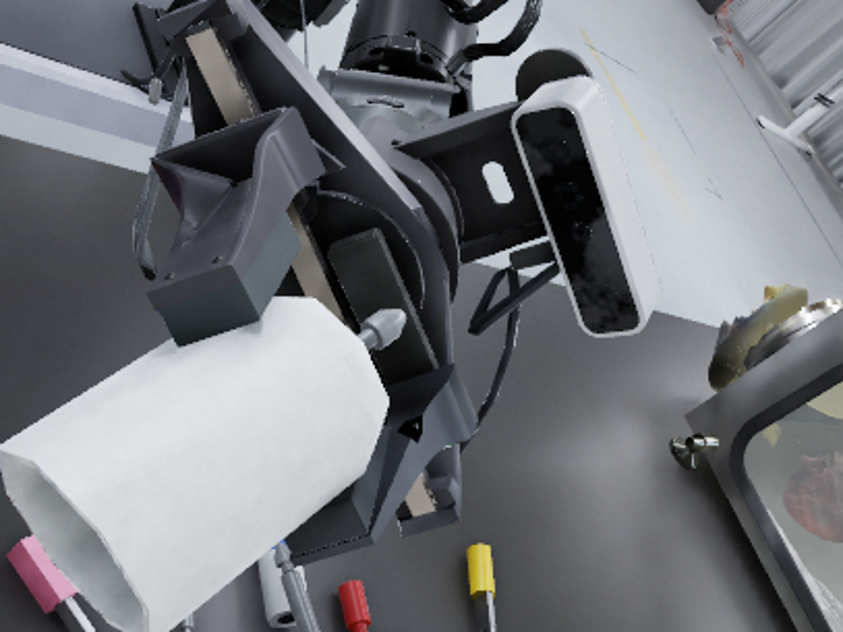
For a two-finger grasp, how wide is the white faceted cylinder at column 154, row 523? (in metres) Round it.
Width-wise, the white faceted cylinder at column 154, row 523 comes in at 0.05m.
Which object has the greater depth, the white faceted cylinder at column 154, row 523 or the pink rectangular block?
Of the white faceted cylinder at column 154, row 523 and the pink rectangular block, the one with the larger depth is the pink rectangular block.
Whats the length of the white faceted cylinder at column 154, row 523
(in metres) Round it.
Judging from the image, the white faceted cylinder at column 154, row 523 is about 0.09m long.
